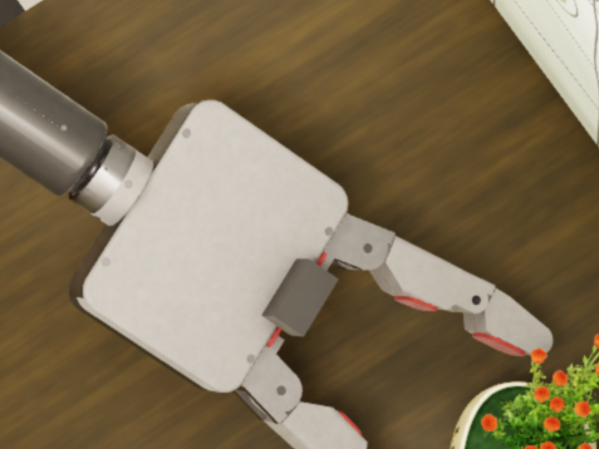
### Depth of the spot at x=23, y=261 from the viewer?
Looking through the camera, the spot at x=23, y=261 is about 1.62 meters away.

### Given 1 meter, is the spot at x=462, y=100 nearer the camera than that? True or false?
False

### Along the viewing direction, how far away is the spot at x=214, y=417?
The spot at x=214, y=417 lies at roughly 1.59 meters from the camera.

